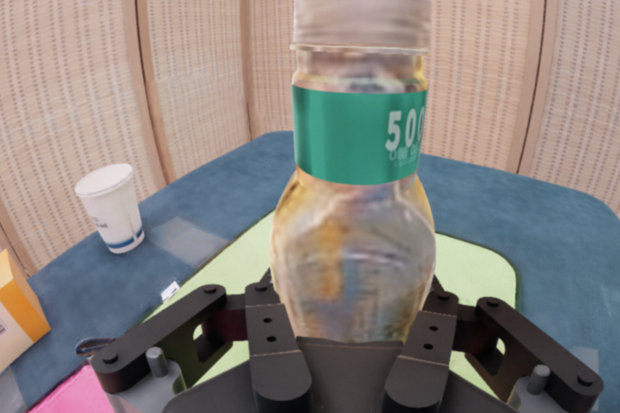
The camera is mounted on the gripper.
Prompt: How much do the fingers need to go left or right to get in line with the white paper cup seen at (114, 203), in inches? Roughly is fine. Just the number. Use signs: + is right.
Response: -10

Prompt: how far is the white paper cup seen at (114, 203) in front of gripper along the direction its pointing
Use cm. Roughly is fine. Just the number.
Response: 12

